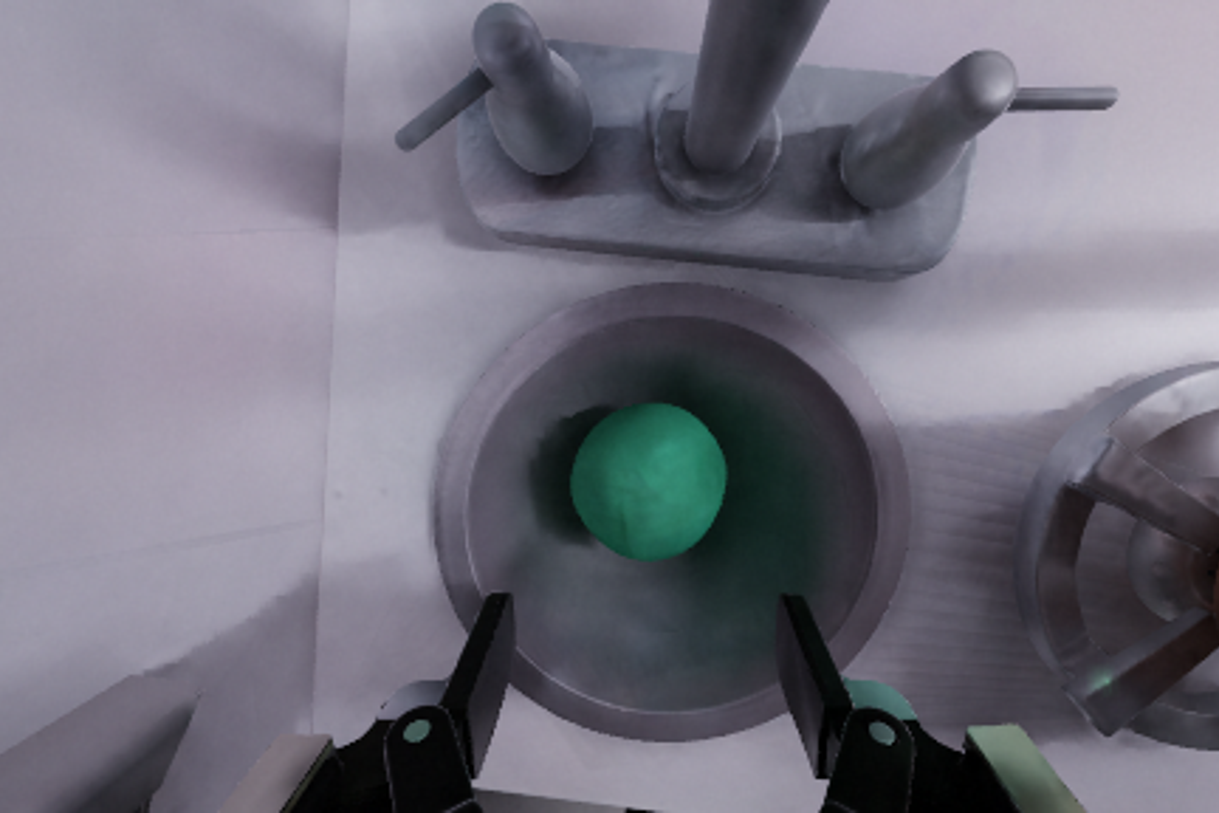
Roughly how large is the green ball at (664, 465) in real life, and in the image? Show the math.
Real size ≈ 6.0 cm
Edges: (594, 536), (703, 426)
Size in pixels = √((703 - 594)² + (536 - 426)²) = 155 px
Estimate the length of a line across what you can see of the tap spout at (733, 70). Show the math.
Real size ≈ 1.9 cm
Edges: (700, 53), (781, 94)
Size in pixels = √((781 - 700)² + (94 - 53)²) = 91 px
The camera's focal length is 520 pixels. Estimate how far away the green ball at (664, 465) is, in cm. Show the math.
Depth = focal length · real size / size in pixels = 520 · 6.0 / 155 = 20.1 cm
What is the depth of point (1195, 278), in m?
0.170
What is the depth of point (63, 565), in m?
0.102
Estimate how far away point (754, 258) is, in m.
0.159
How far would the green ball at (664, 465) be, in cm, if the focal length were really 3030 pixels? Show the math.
Depth = focal length · real size / size in pixels = 3030 · 6.0 / 155 = 117.3 cm
